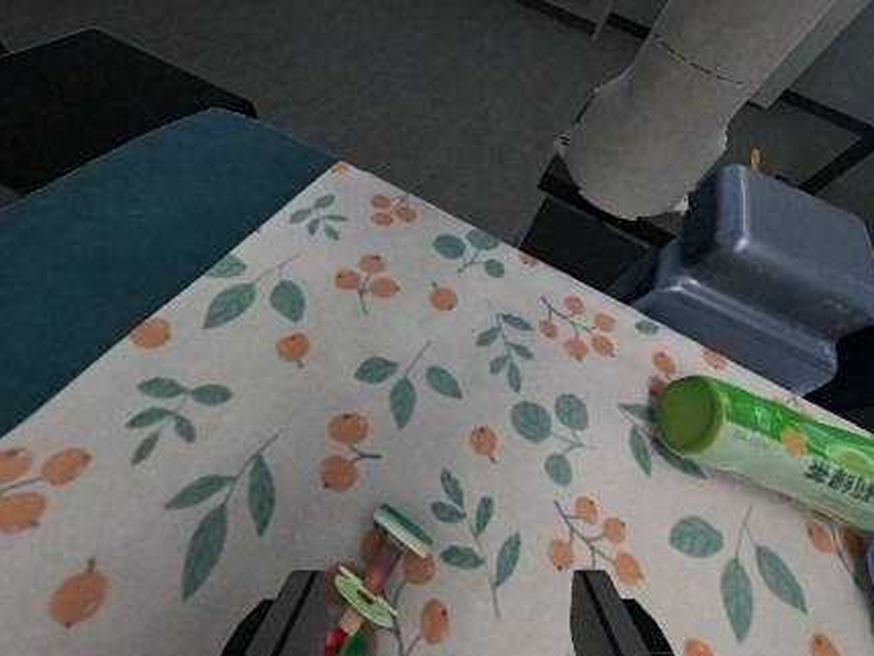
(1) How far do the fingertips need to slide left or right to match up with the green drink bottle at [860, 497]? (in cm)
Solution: right by 28.6 centimeters
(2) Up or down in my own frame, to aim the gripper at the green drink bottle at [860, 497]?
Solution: down
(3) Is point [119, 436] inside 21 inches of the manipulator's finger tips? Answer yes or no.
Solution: yes
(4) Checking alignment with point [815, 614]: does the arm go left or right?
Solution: right
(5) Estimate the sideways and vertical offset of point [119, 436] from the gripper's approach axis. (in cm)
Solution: left by 21.4 centimeters, then down by 2.5 centimeters
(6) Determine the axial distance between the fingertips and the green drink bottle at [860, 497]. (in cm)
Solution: around 14.0 centimeters
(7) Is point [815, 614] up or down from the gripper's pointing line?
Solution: down
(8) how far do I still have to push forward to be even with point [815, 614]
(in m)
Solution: around 0.133 meters
